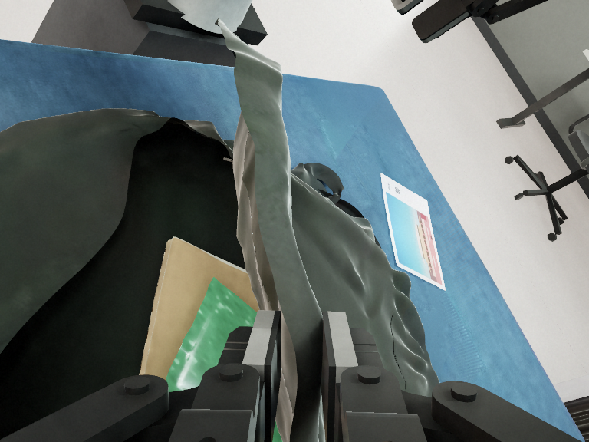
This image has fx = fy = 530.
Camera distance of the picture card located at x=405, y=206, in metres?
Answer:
The depth is 0.668 metres.
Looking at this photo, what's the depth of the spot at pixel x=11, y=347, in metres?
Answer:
Around 0.275 metres.
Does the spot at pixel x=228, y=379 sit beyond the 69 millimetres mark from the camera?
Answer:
Yes
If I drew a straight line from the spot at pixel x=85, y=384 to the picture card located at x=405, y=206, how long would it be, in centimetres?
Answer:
It's about 46.8 centimetres.
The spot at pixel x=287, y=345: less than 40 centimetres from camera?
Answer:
Yes
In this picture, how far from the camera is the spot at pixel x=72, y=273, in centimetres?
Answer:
Its depth is about 28.1 centimetres.
